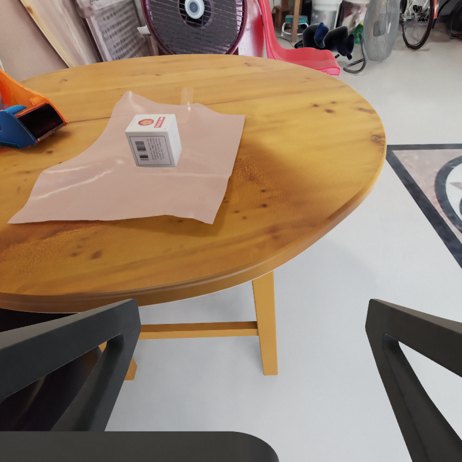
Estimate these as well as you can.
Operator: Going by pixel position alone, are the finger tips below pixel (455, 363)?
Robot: Nope.
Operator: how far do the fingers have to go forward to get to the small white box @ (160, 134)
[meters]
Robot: Close to 0.224 m.
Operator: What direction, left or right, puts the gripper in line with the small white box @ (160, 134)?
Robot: Left, I think.
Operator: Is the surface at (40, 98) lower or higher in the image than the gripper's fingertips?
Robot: The surface at (40, 98) is higher in the image.
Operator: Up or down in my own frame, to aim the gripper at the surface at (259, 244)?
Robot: For pointing at the surface at (259, 244), the required vertical shift in the gripper frame is down.
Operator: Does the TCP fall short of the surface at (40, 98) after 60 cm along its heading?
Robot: nope
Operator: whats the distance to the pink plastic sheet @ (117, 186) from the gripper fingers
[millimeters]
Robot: Around 250 mm to the pink plastic sheet @ (117, 186).
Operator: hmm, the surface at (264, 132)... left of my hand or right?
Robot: Right!
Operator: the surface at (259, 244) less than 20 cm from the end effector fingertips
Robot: yep
